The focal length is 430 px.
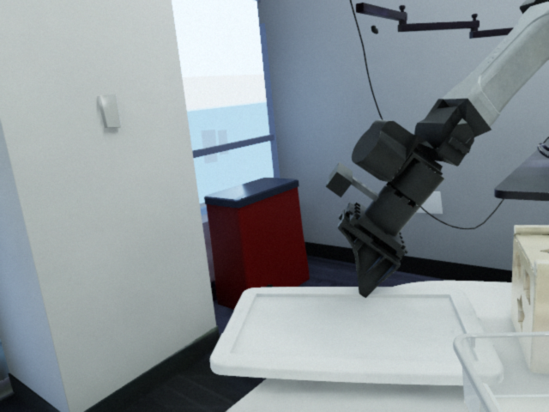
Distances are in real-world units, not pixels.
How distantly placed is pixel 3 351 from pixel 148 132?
3.576 ft

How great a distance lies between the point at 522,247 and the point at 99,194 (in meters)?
1.332

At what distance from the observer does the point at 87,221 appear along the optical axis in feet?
4.873

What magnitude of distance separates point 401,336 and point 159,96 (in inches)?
55.47

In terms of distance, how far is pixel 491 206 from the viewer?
2.225 metres

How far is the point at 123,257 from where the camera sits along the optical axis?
5.261ft

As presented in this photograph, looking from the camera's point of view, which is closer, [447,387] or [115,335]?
[447,387]

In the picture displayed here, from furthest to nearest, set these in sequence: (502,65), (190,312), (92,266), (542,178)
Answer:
(190,312)
(92,266)
(542,178)
(502,65)

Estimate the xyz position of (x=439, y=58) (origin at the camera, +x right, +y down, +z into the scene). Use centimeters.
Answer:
(83.6, -74.5, 219.7)

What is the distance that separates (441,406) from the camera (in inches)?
19.05

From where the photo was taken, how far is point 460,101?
56.5 cm

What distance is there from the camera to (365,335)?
21.67 inches

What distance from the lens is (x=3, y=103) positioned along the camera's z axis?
1254 millimetres

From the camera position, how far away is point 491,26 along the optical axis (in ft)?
6.641

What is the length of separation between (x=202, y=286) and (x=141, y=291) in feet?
1.047

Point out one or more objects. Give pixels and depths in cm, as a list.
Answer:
- white lid (269,335): 56.9 cm
- red bin (268,257): 235.2 cm

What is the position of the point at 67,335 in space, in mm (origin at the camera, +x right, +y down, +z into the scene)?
(-696, 434, 1458)

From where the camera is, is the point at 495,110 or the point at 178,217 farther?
the point at 178,217
